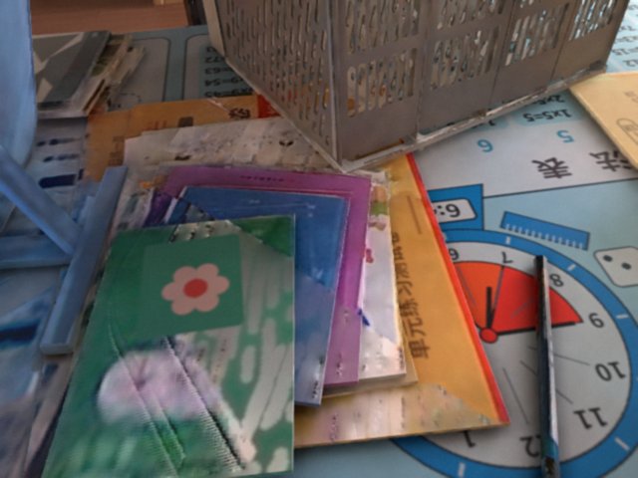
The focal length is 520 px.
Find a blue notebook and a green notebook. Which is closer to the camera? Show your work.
Blue notebook: at (316, 296), depth ≈ 33.9 cm
Green notebook: at (147, 388), depth ≈ 29.4 cm
Depths: 29.4 < 33.9
Closer: green notebook
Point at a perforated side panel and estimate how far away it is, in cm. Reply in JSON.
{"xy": [251, 9], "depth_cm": 47.6}
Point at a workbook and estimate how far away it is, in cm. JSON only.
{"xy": [379, 276], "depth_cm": 35.8}
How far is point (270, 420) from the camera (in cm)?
27.8
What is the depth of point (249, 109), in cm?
52.0
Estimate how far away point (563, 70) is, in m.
0.51
